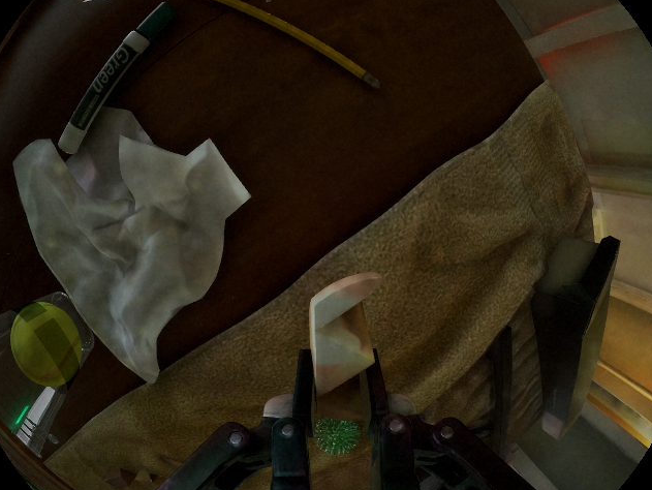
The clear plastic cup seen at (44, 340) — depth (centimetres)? approximately 8.9 cm
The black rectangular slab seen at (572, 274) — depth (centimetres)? approximately 17.7 cm
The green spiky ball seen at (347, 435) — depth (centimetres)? approximately 17.0 cm
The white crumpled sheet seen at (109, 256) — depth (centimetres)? approximately 12.4 cm
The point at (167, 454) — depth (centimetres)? approximately 17.7 cm
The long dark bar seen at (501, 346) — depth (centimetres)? approximately 19.9 cm
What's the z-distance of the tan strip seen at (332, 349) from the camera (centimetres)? approximately 9.6 cm
